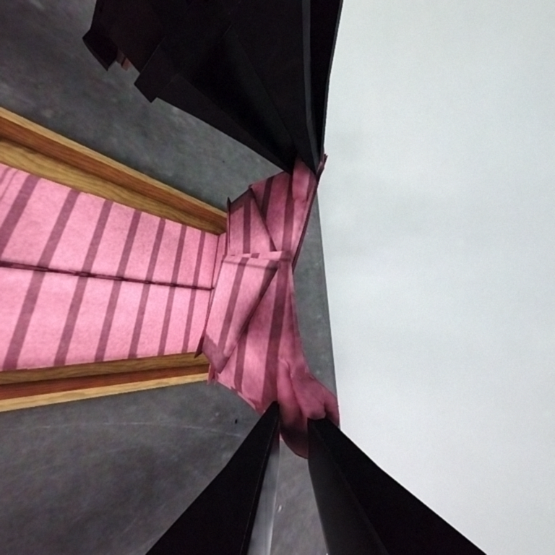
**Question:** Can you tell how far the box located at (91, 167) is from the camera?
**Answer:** 6.9 in

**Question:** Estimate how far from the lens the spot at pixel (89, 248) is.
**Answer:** 6.8 in

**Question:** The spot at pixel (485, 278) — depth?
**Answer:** 9.6 in

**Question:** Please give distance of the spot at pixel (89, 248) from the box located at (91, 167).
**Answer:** 3.5 in

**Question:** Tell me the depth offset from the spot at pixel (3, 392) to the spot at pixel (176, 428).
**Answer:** 3.3 in

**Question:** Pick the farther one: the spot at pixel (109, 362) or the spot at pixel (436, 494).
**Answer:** The spot at pixel (436, 494)

